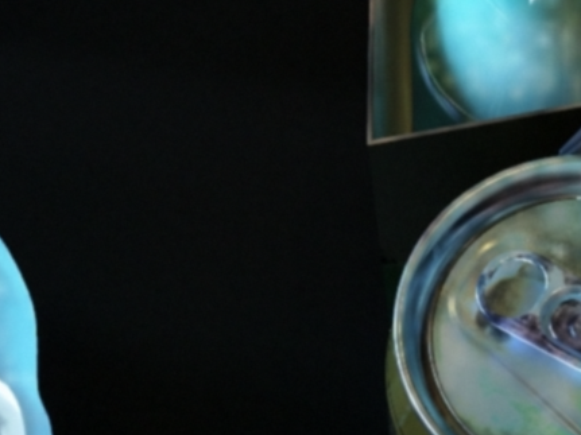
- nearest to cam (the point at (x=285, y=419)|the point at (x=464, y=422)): the point at (x=464, y=422)
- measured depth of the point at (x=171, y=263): 26.2 inches
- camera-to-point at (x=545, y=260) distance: 19.8 inches
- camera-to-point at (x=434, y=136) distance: 21.6 inches
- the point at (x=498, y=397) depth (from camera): 19.5 inches
